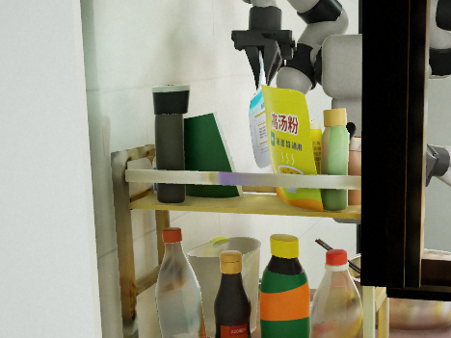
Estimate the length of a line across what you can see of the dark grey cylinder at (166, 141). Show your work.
Actual size ≈ 4.4 cm
Edge pixels: (155, 142), (183, 141)
Size in the image = √((183 − 155)² + (142 − 141)²) = 28 px
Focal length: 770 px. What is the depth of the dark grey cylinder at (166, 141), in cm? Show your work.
Distance = focal length × actual size / size in the image = 770 × 4.4 / 28 = 121.0 cm
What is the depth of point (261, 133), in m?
1.286
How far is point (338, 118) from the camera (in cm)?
111.0
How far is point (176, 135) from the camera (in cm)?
117.5
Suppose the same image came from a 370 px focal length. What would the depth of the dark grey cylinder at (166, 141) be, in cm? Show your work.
Distance = focal length × actual size / size in the image = 370 × 4.4 / 28 = 58.1 cm
